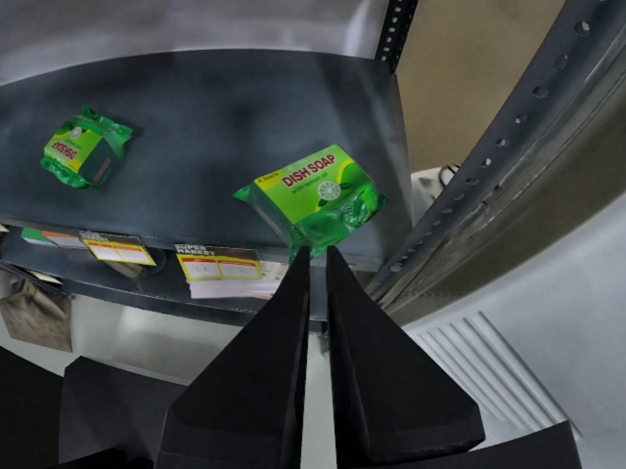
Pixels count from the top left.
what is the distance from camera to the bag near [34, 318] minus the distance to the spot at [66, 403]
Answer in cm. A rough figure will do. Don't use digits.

eighteen centimetres

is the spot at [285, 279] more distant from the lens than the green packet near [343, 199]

no

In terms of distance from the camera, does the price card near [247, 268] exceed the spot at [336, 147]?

yes

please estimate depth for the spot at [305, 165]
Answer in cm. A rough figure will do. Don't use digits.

thirty centimetres

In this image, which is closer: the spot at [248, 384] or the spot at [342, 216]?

the spot at [248, 384]

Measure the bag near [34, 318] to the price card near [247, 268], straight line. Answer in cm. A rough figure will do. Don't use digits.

one hundred nineteen centimetres

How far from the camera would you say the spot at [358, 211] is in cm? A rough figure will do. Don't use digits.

thirty-one centimetres

